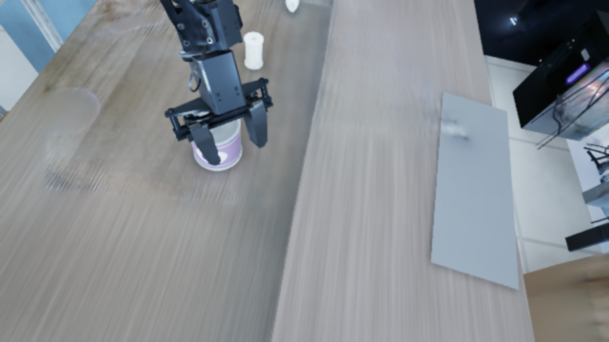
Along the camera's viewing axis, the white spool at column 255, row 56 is 0.498 meters out.
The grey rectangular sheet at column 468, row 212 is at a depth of 0.293 meters.
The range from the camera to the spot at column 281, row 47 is 0.552 meters.
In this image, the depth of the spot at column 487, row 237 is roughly 0.284 meters.
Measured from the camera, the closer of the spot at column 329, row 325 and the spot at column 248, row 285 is the spot at column 329, row 325.
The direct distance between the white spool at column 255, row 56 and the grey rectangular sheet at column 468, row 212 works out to 0.371 meters.
